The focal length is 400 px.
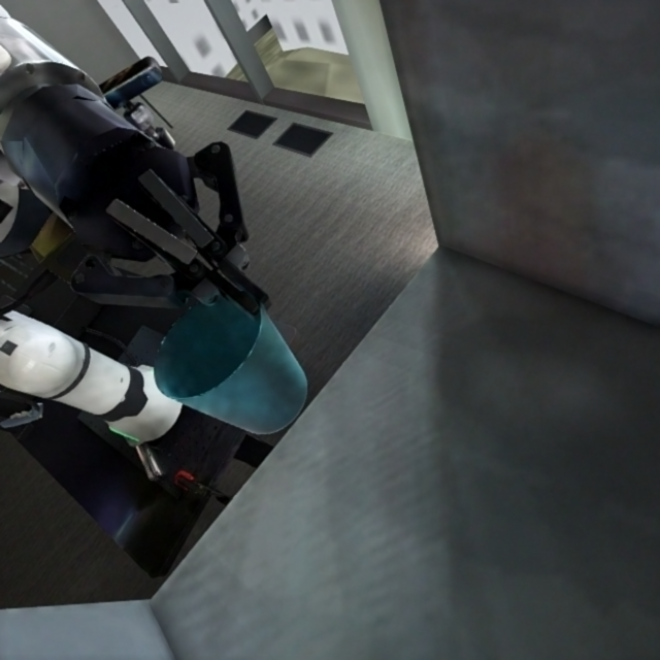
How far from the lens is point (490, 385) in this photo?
7.08 inches

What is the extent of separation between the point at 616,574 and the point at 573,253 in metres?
0.118

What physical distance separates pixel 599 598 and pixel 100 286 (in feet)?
0.874

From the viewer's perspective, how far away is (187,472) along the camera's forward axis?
87.5 centimetres

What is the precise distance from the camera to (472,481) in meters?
0.164

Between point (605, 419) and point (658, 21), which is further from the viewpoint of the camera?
point (605, 419)

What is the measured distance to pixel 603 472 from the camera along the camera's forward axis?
0.488 feet

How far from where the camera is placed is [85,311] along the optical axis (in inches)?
50.25

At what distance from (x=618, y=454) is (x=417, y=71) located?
0.526ft

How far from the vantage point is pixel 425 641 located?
5.67 inches

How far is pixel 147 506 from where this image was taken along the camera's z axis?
886 mm

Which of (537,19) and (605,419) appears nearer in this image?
(537,19)

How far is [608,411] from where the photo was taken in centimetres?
15.8

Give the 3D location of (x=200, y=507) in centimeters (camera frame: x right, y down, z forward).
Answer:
(-27.5, 37.8, 84.9)

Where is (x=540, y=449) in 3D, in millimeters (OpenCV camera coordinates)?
(85, 48, 160)

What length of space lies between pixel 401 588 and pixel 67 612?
130 mm

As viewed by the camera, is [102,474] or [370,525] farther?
[102,474]
